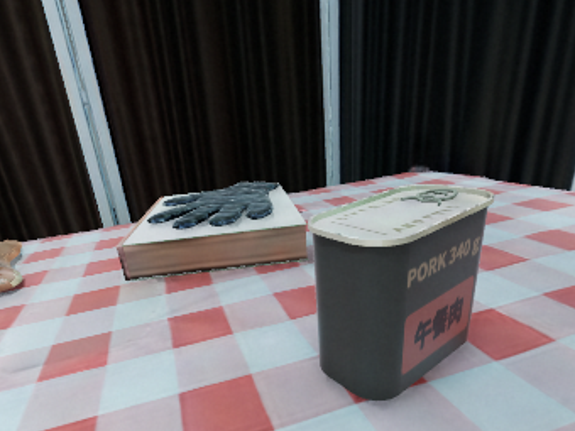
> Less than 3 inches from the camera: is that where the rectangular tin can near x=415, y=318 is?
No.
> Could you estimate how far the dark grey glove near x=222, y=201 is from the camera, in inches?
15.6 inches.
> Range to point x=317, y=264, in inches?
6.6 inches.
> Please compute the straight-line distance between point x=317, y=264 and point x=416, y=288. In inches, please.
1.7 inches.
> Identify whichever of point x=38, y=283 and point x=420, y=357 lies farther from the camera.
Point x=38, y=283.
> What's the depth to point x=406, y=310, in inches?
6.1 inches.
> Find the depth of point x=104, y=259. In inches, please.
14.8 inches.
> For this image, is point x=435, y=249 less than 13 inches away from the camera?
Yes.
